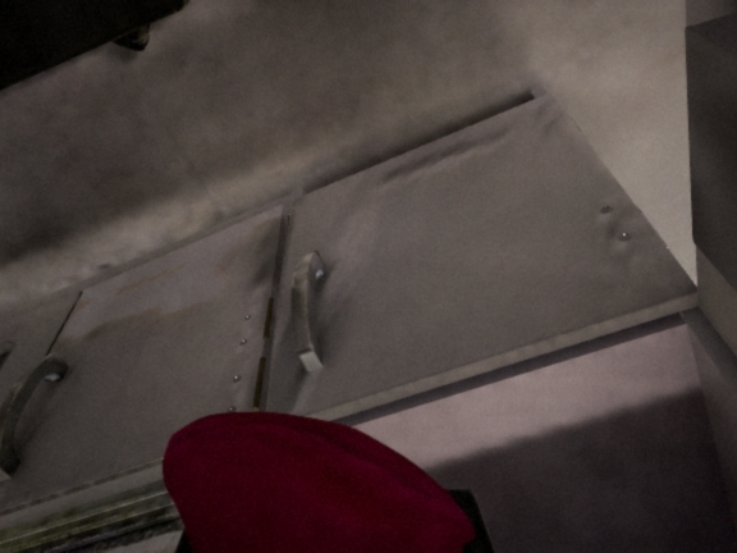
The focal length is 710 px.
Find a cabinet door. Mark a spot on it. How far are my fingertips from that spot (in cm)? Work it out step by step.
Where the fingertips would meet: pixel (336, 518), depth ≈ 16.6 cm
Cabinet door: pixel (379, 295), depth ≈ 48.0 cm
Forward = object depth − fingertip depth = 48.0 − 16.6 = 31.4 cm
Right of the fingertips ≈ 2.9 cm
Down from the fingertips ≈ -4.4 cm
Straight-line distance = √(forward² + right² + down²) = √(31.4² + 2.9² + (-4.4)²) = 31.8 cm
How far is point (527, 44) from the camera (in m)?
0.634
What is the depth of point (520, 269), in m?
0.437
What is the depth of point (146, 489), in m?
0.420
